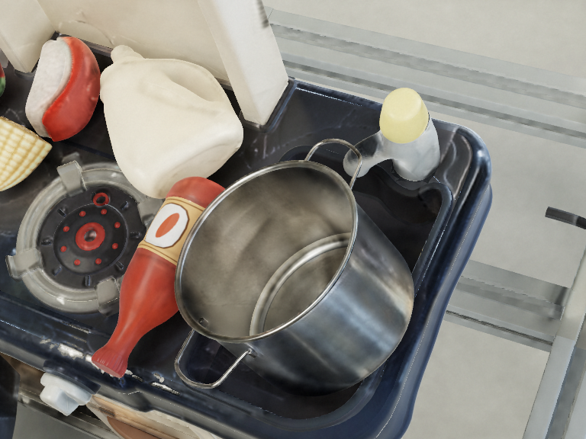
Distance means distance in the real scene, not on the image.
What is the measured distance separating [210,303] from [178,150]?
0.077 meters

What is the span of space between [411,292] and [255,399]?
97 millimetres

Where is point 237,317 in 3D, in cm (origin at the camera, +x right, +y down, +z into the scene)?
(-2.7, 4.9, 57.5)

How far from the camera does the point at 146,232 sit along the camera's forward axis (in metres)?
0.594

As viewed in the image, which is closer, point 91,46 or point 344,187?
point 344,187

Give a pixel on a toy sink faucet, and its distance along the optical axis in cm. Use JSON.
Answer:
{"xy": [419, 160], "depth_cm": 56.7}

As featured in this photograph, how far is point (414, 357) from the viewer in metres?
0.556

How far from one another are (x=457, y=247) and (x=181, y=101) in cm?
15.6

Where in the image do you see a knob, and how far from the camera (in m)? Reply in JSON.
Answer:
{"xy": [60, 389], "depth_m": 0.575}

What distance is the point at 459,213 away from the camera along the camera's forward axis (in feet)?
1.876

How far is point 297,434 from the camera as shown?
537 mm

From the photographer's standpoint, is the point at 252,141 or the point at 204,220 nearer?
the point at 204,220

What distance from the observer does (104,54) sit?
25.71 inches

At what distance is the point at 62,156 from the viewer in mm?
627

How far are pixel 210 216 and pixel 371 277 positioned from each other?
0.295 feet

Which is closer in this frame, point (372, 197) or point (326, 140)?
point (326, 140)

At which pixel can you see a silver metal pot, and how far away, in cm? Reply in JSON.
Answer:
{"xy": [312, 274], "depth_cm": 58.8}

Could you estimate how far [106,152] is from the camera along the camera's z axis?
2.049 ft

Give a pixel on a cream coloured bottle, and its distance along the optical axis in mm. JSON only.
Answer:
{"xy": [181, 139], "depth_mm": 569}

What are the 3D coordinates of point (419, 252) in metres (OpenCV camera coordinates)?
(0.065, 0.017, 0.592)

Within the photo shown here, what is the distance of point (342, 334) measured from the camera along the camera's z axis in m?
0.509
